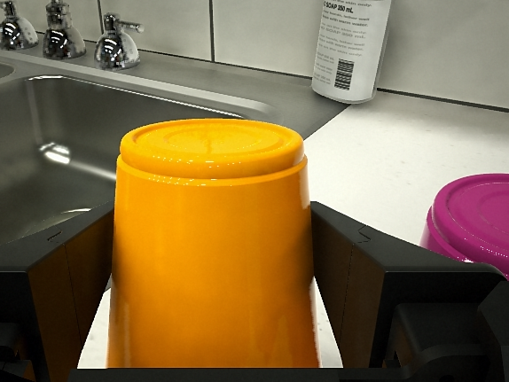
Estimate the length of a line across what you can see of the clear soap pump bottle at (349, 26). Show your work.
Physical span ~ 7.0 cm
Endpoints: (321, 21), (388, 34)
Span in pixels = sqrt((388 - 321)**2 + (34 - 21)**2) = 68 px
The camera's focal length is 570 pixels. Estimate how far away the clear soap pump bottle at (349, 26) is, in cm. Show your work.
Depth = focal length * physical span / span in pixels = 570 * 7.0 / 68 = 58.7 cm
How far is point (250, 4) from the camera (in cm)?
68.8
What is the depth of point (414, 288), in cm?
12.7
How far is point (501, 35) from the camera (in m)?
0.545
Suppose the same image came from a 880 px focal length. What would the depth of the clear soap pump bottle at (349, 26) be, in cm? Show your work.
Depth = focal length * physical span / span in pixels = 880 * 7.0 / 68 = 90.6 cm
